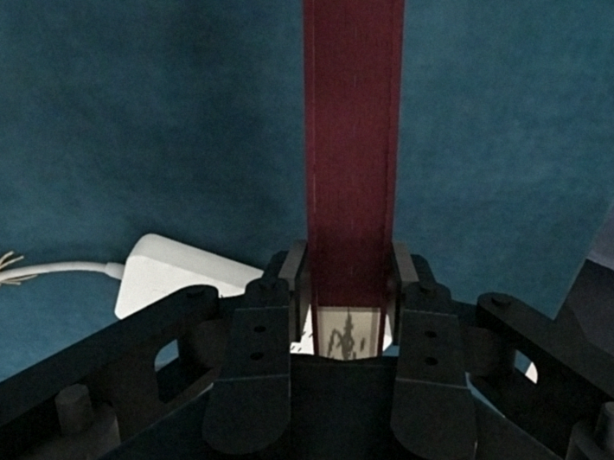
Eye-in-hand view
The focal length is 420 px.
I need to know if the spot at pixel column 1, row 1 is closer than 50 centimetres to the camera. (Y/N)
Y
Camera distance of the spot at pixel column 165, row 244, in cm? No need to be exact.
It's about 35 centimetres away.
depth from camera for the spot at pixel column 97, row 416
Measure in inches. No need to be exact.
It's 3 inches away.
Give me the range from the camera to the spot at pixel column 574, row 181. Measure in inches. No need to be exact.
It's about 11 inches away.
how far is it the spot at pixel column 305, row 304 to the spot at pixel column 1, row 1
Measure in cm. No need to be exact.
They're about 25 centimetres apart.
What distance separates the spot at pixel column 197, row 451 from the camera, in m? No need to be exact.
Looks like 0.07 metres.
